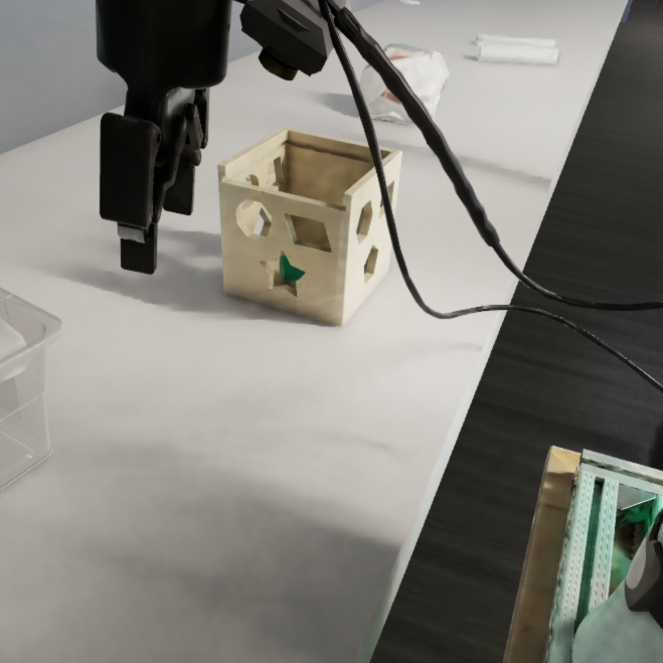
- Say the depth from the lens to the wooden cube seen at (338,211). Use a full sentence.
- The estimated depth of the wooden cube seen at (338,211) from the camera is 62.2 centimetres.
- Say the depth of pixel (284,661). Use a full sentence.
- The estimated depth of pixel (284,661) from the camera is 38.1 centimetres.
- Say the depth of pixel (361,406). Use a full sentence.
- The estimated depth of pixel (361,406) from the camera is 58.3 centimetres.
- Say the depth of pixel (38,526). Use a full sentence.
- The estimated depth of pixel (38,526) from the camera is 45.6 centimetres.
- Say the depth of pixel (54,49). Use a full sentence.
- The estimated depth of pixel (54,49) from the camera is 107.2 centimetres.
